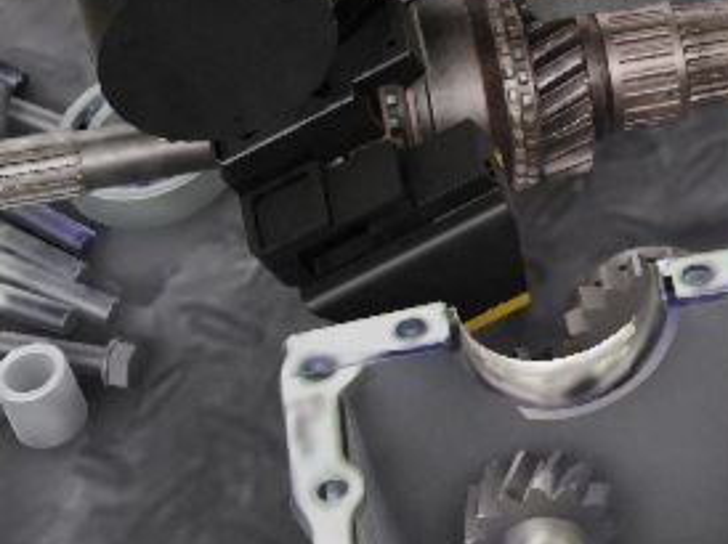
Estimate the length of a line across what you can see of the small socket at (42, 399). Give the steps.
Real size ~ 2.8 cm
Opposite edges: (18, 347), (62, 443)
Size in the image = sqrt((62 - 18)**2 + (443 - 347)**2) = 106 px
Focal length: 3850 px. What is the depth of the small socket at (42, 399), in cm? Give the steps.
Distance = focal length * real size / size in the image = 3850 * 2.8 / 106 = 101.7 cm
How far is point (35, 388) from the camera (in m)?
1.04
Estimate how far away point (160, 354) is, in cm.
105.2
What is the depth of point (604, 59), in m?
1.06
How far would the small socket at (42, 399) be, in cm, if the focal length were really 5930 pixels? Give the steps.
Distance = focal length * real size / size in the image = 5930 * 2.8 / 106 = 156.6 cm
